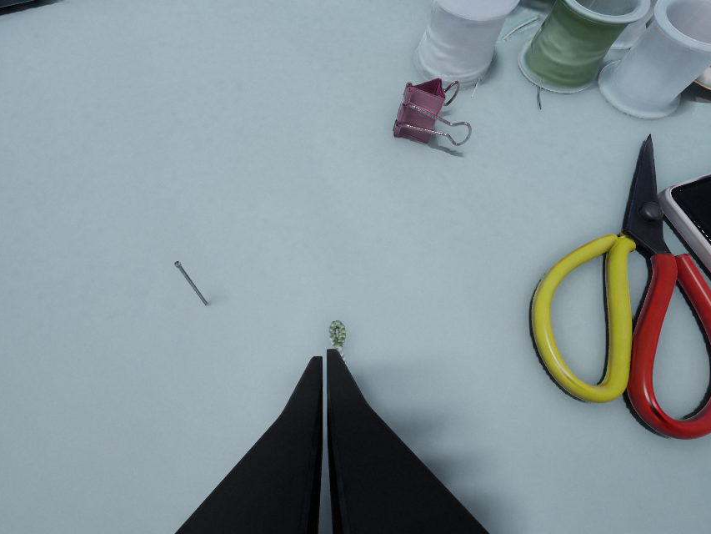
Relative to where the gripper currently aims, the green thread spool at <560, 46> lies 14 cm right and 9 cm up.
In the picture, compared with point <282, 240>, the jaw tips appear lower.
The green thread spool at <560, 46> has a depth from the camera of 21 cm.
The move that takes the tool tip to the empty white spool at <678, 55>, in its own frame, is 19 cm right, 9 cm up and 14 cm forward.
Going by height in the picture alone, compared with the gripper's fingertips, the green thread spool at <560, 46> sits higher.
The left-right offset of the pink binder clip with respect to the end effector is 5 cm right.
